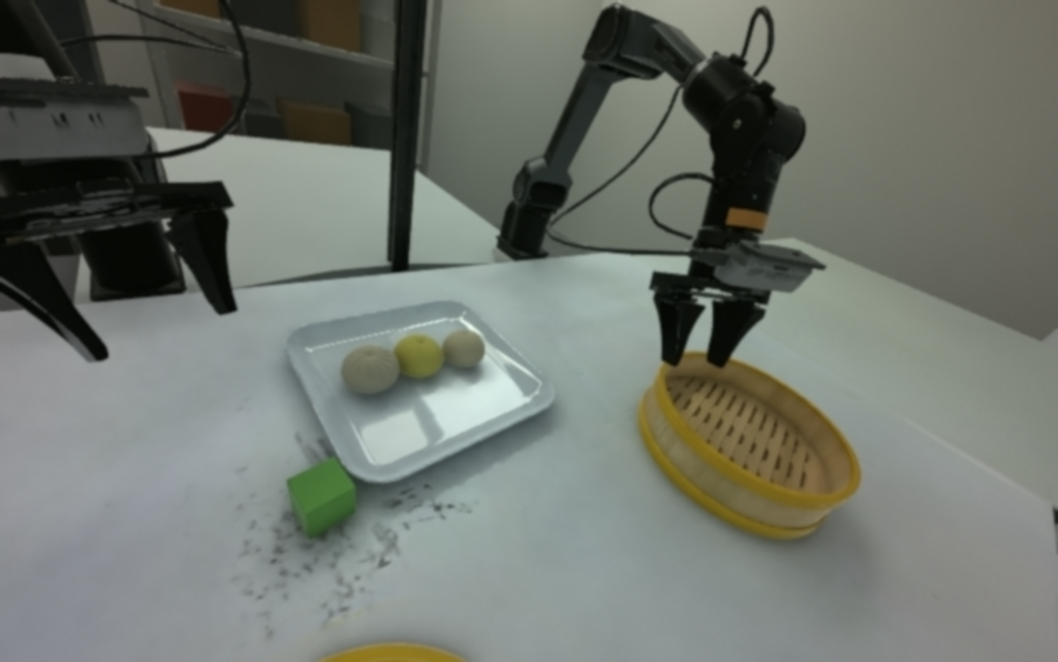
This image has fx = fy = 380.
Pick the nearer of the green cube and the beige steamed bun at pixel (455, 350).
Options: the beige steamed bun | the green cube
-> the green cube
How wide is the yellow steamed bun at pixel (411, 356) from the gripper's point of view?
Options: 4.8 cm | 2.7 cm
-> 4.8 cm
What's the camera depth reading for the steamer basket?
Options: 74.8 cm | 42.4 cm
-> 42.4 cm
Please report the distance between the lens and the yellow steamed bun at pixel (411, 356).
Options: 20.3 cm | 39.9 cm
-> 39.9 cm
